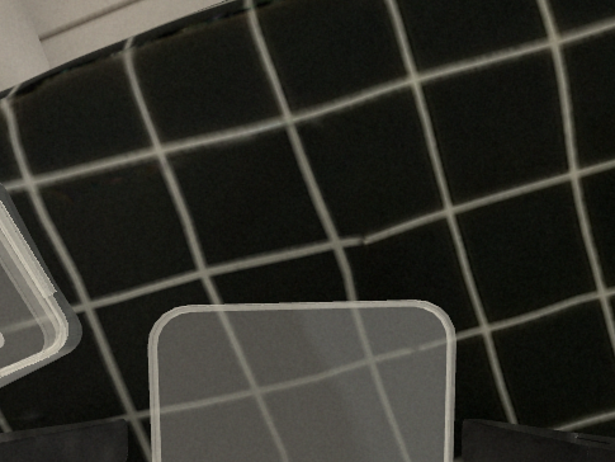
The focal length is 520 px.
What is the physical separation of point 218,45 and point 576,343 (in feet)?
0.41

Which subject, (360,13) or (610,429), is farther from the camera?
(610,429)

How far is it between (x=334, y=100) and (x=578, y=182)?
2.68 inches

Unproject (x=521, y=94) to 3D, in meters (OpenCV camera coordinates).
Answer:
(0.053, -0.034, 0.130)

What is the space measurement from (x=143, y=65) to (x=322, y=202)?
0.188ft

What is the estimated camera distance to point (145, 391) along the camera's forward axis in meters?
0.15

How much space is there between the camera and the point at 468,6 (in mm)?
127

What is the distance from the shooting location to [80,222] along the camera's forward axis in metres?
0.14

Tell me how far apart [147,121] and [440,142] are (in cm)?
7.5

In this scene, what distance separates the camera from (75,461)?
10.8 centimetres

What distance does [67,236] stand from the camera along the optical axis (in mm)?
135

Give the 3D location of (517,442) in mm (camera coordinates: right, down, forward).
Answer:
(41, 41, 103)

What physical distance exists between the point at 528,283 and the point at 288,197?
7.0 cm

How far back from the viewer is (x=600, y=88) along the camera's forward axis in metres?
0.13

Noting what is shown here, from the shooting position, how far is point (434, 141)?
13.5cm

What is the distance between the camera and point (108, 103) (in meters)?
0.13

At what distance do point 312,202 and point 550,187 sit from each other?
0.06m

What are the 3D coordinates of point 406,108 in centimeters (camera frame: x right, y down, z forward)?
(2.5, -3.1, 13.3)

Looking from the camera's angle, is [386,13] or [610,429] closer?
[386,13]

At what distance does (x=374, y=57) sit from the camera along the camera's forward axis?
0.13 metres
